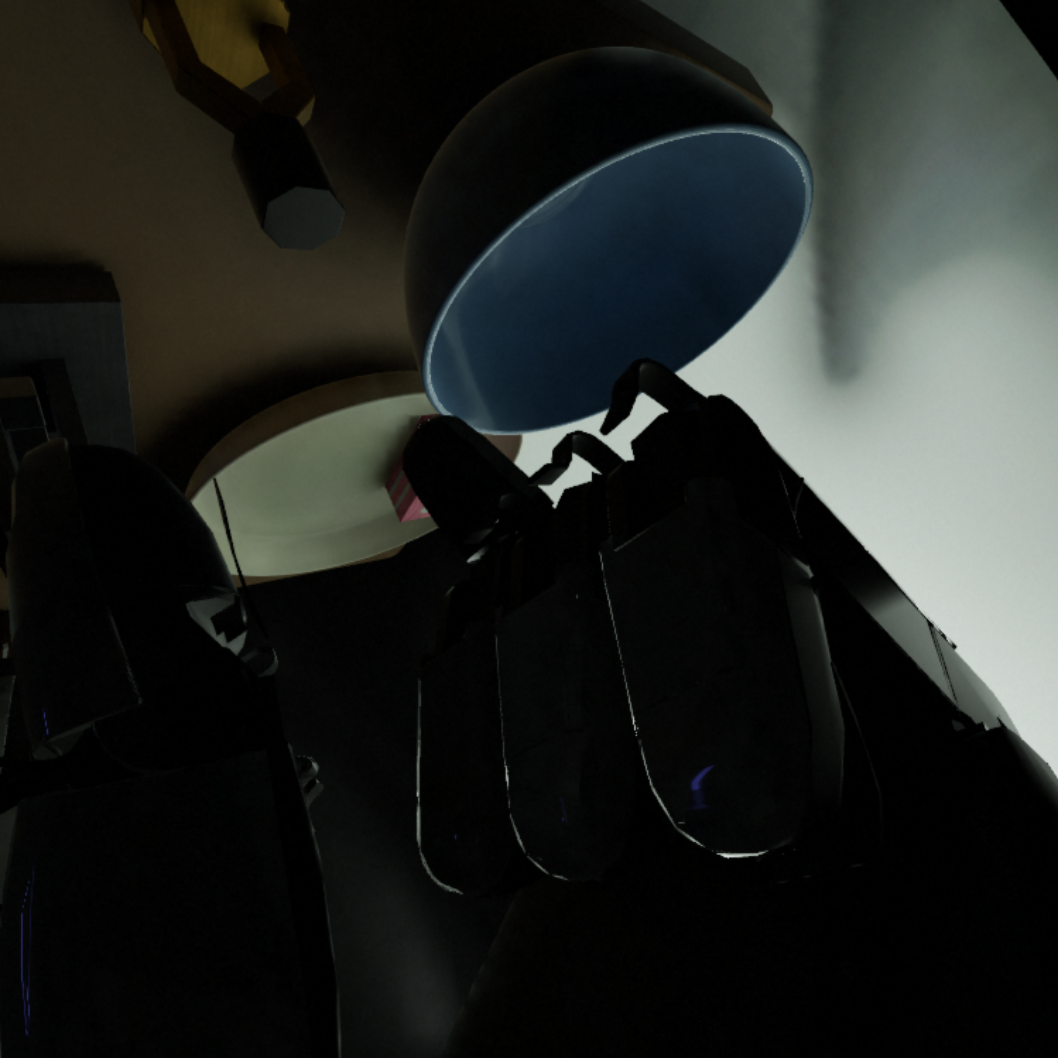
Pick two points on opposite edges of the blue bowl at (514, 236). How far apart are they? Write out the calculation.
Real span ≈ 13.3 cm
Edges: (426, 394), (733, 87)
Apparent span = √((733 - 426)² + (394 - 87)²) = 434 px
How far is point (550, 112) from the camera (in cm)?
17.6
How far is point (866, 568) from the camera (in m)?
0.086
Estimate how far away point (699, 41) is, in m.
0.264
